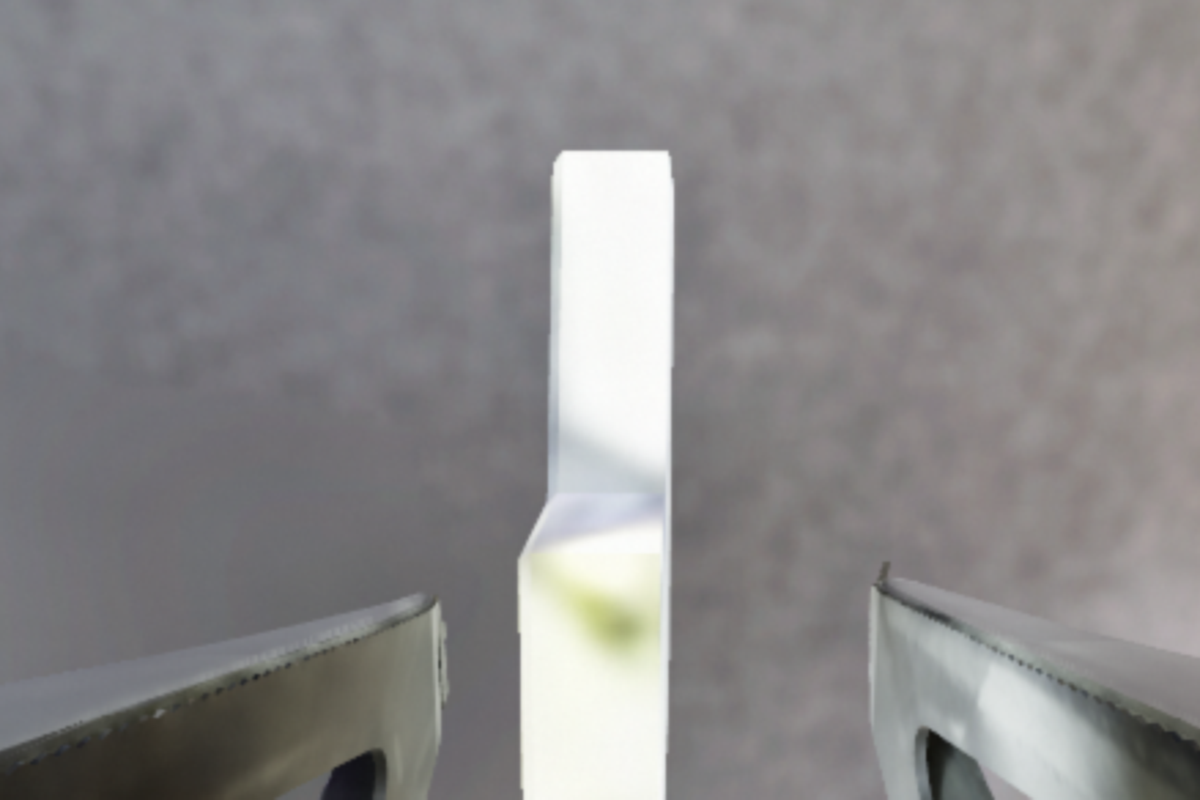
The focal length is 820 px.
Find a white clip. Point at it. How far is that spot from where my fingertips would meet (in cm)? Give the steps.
Where the fingertips would meet: at (658, 638), depth ≈ 9.2 cm
White clip: at (598, 267), depth ≈ 8.4 cm
Forward = object depth - fingertip depth = 8.4 - 9.2 = -0.8 cm
Right of the fingertips ≈ -0.6 cm
Down from the fingertips ≈ -4.1 cm
Distance = √(forward² + right² + down²) = √((-0.8)² + (-0.6)² + (-4.1)²) = 4.2 cm
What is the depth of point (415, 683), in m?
0.079
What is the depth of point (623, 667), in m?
0.070
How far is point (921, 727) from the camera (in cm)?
7.2
